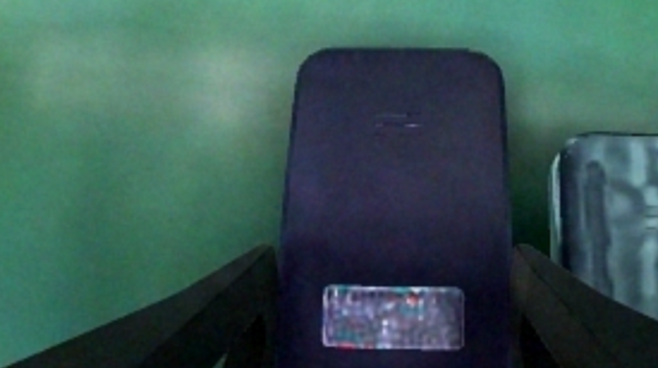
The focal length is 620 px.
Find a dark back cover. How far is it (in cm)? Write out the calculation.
Location: (427, 187)
Edge pixels: (280, 285), (509, 285)
Size in the image = 509 − 280 = 229 px
Real size ≈ 4.6 cm
Distance = focal length × real size / size in the image = 620 × 4.6 / 229 = 12.5 cm
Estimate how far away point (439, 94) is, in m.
0.13
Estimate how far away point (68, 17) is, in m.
0.16
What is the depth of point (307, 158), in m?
0.13
